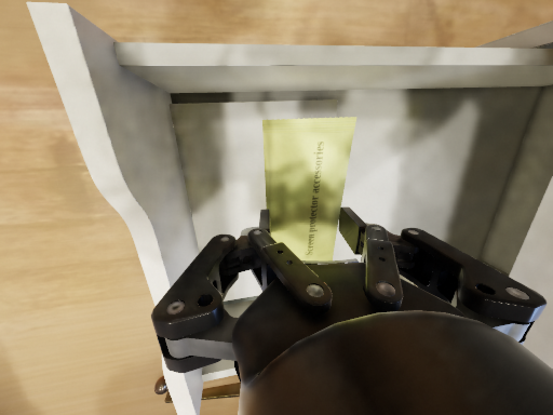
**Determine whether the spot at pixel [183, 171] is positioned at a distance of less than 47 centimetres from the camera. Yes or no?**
yes

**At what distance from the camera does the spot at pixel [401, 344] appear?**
~3.5 centimetres

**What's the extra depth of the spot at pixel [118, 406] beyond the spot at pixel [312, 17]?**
~33.2 centimetres

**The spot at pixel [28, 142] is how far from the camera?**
~48.5 centimetres

